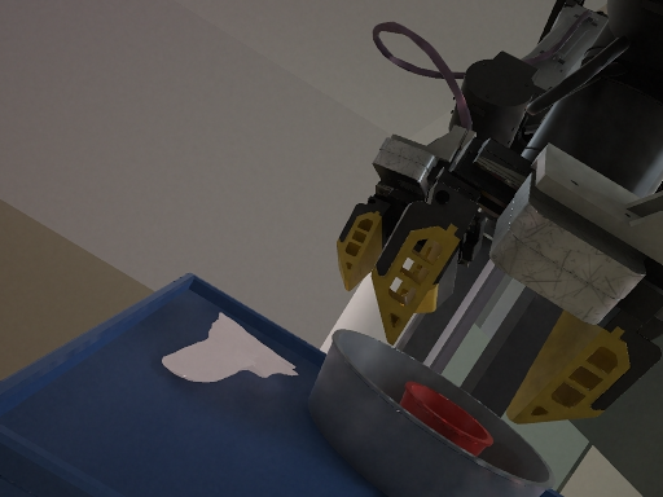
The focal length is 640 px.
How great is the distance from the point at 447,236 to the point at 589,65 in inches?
3.26

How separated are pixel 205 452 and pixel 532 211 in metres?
0.20

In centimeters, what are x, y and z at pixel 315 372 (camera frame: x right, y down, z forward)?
(-1.3, 10.3, 53.0)

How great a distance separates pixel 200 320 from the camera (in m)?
0.48

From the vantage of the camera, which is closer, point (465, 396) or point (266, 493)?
point (266, 493)

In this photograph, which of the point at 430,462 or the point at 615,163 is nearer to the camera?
the point at 615,163

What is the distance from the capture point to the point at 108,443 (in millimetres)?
268

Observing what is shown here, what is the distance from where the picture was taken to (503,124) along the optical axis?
51.4cm

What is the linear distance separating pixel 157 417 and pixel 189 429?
18 mm

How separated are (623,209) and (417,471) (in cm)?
22.3

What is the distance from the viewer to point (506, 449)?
1.614 feet

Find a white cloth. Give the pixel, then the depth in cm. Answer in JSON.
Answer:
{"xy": [224, 335], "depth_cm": 45.2}

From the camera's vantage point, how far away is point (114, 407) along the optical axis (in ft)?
0.98

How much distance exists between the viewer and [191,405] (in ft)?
1.13

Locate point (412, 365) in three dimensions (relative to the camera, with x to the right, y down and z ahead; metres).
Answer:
(0.068, 0.099, 0.536)

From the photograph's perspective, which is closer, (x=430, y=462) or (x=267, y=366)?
(x=430, y=462)

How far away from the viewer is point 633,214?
207 millimetres

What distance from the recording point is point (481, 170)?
0.28m
